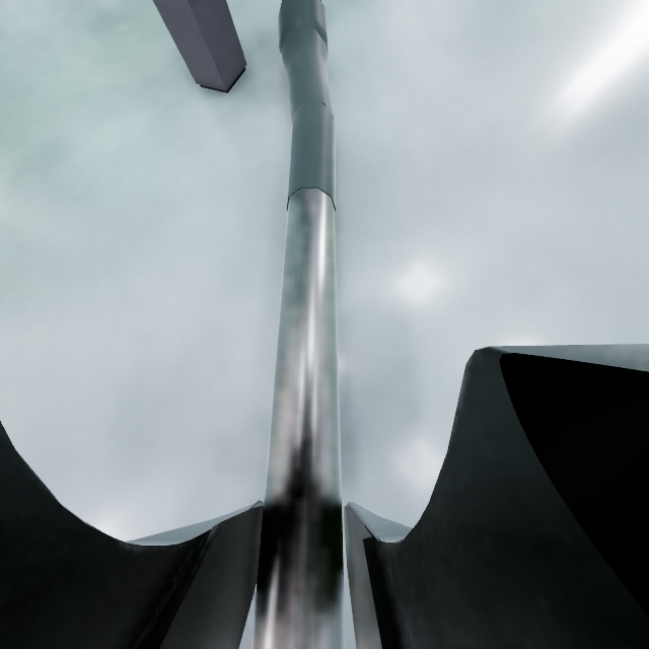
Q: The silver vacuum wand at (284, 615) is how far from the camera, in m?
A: The camera is 0.063 metres from the silver vacuum wand at (284, 615).
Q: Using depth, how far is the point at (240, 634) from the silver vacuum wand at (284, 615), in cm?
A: Somewhere around 1.5 centimetres.
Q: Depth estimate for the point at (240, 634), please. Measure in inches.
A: It's 2.5 inches away.
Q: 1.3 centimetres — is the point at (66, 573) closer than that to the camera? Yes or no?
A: No.
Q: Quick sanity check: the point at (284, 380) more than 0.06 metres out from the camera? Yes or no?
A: Yes.
